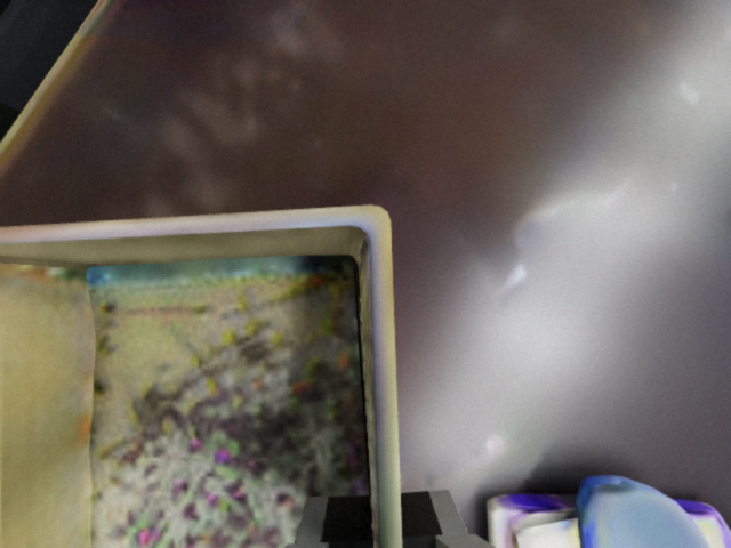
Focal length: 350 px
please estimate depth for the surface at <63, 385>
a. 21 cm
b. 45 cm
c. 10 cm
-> c
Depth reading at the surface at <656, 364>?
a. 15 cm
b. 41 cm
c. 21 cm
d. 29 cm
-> c
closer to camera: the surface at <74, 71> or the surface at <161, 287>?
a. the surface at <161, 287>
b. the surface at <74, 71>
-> a
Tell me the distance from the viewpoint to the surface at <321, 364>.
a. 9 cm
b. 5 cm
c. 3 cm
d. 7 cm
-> a
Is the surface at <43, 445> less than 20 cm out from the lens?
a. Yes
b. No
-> a
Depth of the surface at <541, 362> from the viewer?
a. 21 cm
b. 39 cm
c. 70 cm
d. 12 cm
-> a
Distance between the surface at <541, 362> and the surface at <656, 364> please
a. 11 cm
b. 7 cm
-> b
